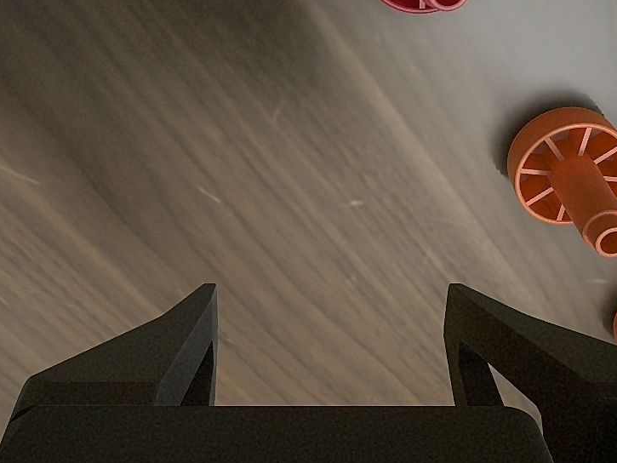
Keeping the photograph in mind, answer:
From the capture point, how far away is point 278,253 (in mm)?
279

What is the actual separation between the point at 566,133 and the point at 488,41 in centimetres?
3.7

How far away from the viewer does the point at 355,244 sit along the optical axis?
0.911 ft

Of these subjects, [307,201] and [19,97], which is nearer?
[19,97]

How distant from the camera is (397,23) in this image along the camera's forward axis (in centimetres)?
23.7

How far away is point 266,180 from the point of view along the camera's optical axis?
0.864ft

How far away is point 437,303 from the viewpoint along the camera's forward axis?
29.2 cm

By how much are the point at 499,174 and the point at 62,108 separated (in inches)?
5.32

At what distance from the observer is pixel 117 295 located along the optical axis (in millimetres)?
287

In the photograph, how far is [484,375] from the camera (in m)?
0.179

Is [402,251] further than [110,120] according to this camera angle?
Yes

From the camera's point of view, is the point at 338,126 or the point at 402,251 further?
the point at 402,251

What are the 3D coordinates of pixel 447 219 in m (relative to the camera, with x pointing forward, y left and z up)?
(0.273, -0.045, 0.004)

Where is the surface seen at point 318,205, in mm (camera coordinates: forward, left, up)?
(269, -3, 8)

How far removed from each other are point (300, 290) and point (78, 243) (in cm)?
7.6

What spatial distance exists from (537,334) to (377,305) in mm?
149

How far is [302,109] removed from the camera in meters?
0.251
